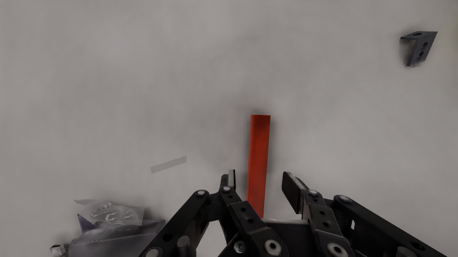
Starting from the current fingertip position, how should the arm move in the gripper frame to reach pixel (166, 84)? Report lengths in centimeters. Format: JSON Use signs: + is right and up and forward.
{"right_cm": -10, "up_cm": 10, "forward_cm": 1}
Which way to pixel (204, 28) from the tool tip, left or right? Format: JSON
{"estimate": "left"}
Work out where to send the fingers, relative to themselves, to reach pixel (442, 7). Report lengths in centimeters. Format: JSON Positive means right and up and forward.
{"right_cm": 18, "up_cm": 17, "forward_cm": 1}
Would a 3.5 centimetres advance of the TCP along its approach vector fall short of pixel (204, 28)? Format: JSON
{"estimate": false}
What's the image-vertical offset of pixel (204, 28) from the gripper's line in the wrist camera? Report lengths in centimeters. Format: JSON Positive means up.
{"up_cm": 16}
